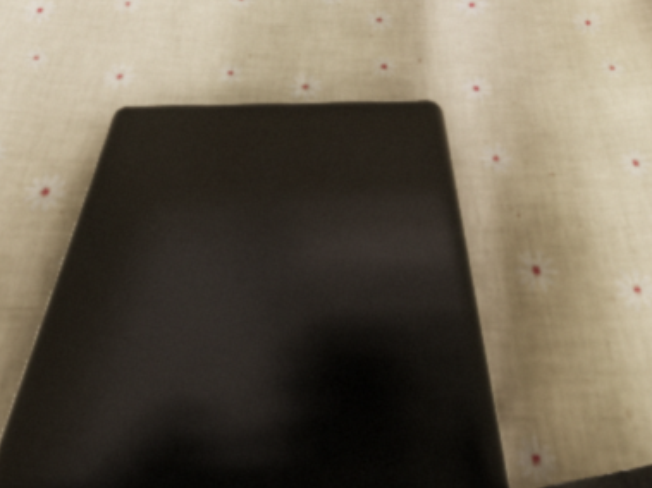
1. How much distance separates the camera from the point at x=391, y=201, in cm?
8.8
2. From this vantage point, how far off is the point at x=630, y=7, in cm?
13.1
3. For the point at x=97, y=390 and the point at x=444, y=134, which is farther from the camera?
point at x=444, y=134
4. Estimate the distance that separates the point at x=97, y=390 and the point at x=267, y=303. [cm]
2.8
